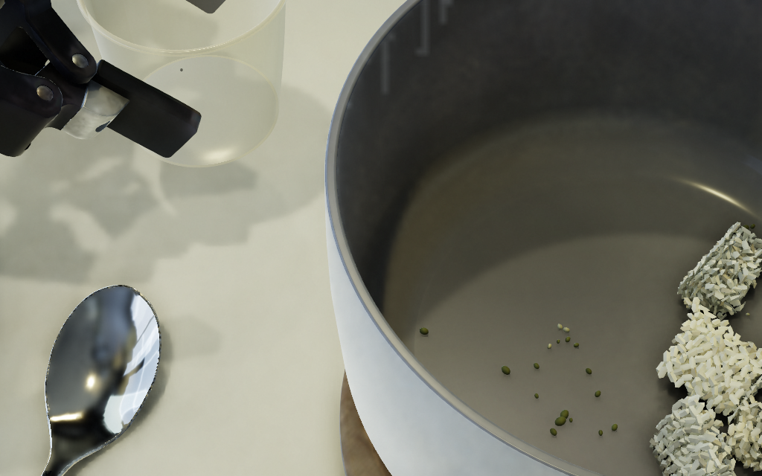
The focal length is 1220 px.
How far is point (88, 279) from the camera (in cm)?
45.7
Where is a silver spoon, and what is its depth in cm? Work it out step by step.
Pixel: (123, 343)
Edge pixels: (85, 457), (119, 284)
Apparent size = sqrt((119 - 85)^2 + (457 - 284)^2) = 176 px
True size: about 6.1 cm
Distance = focal length * true size / apparent size = 1220 * 6.1 / 176 = 42.3 cm
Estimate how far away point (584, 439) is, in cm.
40.2
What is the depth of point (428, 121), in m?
0.422
